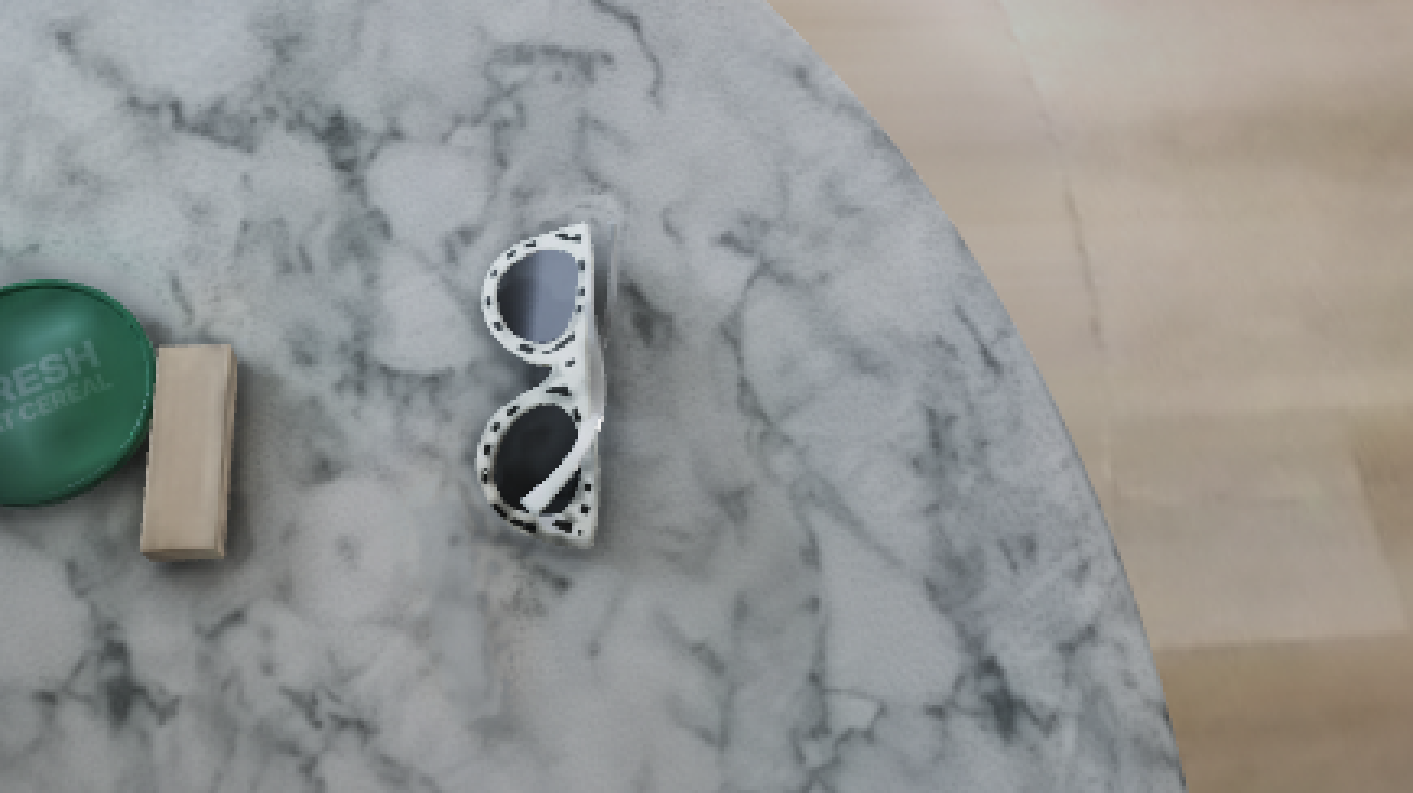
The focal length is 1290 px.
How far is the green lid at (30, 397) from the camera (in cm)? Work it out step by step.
Actual size ≈ 8.6 cm
Endpoints: (30, 280), (30, 509)
Size in pixels = 509 − 280 = 229 px
Depth = focal length × actual size / size in pixels = 1290 × 8.6 / 229 = 48.4 cm
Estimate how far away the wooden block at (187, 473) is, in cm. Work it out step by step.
Actual size ≈ 7.6 cm
Endpoints: (182, 558), (196, 344)
Size in pixels = √((196 − 182)² + (558 − 344)²) = 214 px
Depth = focal length × actual size / size in pixels = 1290 × 7.6 / 214 = 45.8 cm
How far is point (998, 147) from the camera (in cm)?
141.7
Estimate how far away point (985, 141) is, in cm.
141.9
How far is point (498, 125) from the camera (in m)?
0.520
